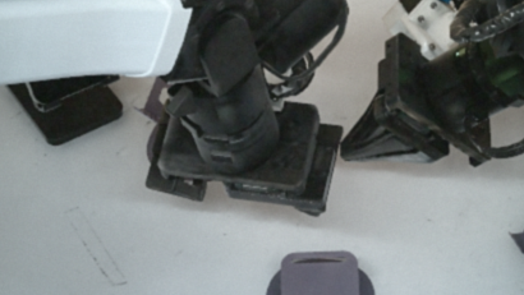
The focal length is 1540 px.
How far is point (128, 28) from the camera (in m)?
0.851
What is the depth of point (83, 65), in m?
0.844
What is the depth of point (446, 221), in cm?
122.3
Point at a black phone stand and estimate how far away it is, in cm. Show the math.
Location: (64, 125)
Edges: (27, 115), (122, 106)
Size in the image = √((122 - 27)² + (115 - 106)²) = 95 px
Physical size ≈ 7.9 cm
Distance = focal length × physical size / size in the image = 1540 × 7.9 / 95 = 128.1 cm
